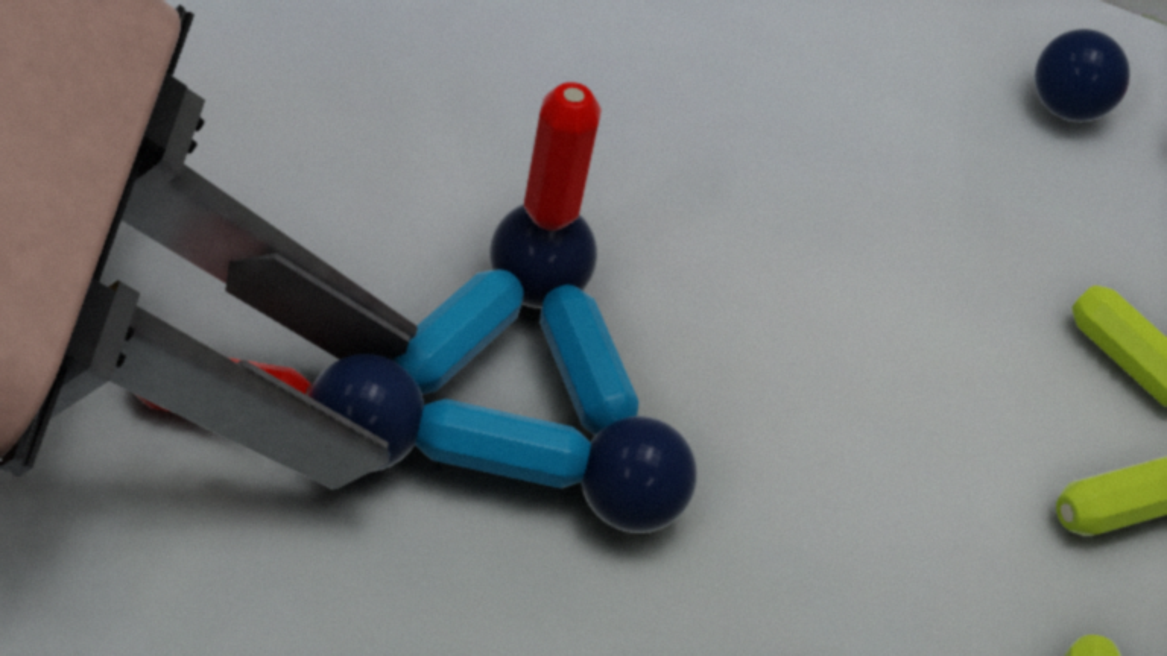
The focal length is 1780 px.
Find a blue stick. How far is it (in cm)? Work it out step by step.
Position in the image: (468, 442)
Endpoints: (419, 425), (587, 462)
Size in pixels = √((587 - 419)² + (462 - 425)²) = 172 px
Real size ≈ 4.9 cm
Depth = focal length · real size / size in pixels = 1780 · 4.9 / 172 = 50.7 cm
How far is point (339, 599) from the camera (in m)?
0.50
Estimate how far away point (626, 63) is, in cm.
63.8
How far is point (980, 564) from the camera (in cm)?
54.5
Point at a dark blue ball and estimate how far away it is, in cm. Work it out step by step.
Position in the image: (638, 462)
Endpoints: (626, 531), (655, 419)
Size in pixels = √((655 - 626)² + (531 - 419)²) = 116 px
Real size ≈ 3.3 cm
Depth = focal length · real size / size in pixels = 1780 · 3.3 / 116 = 50.6 cm
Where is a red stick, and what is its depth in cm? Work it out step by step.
Position in the image: (561, 149)
Endpoints: (533, 150), (590, 162)
Size in pixels = √((590 - 533)² + (162 - 150)²) = 58 px
Real size ≈ 1.7 cm
Depth = focal length · real size / size in pixels = 1780 · 1.7 / 58 = 52.2 cm
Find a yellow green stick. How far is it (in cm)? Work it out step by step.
Position in the image: (1144, 498)
Endpoints: (1108, 472), (1123, 526)
Size in pixels = √((1123 - 1108)² + (526 - 472)²) = 56 px
Real size ≈ 1.7 cm
Depth = focal length · real size / size in pixels = 1780 · 1.7 / 56 = 54.0 cm
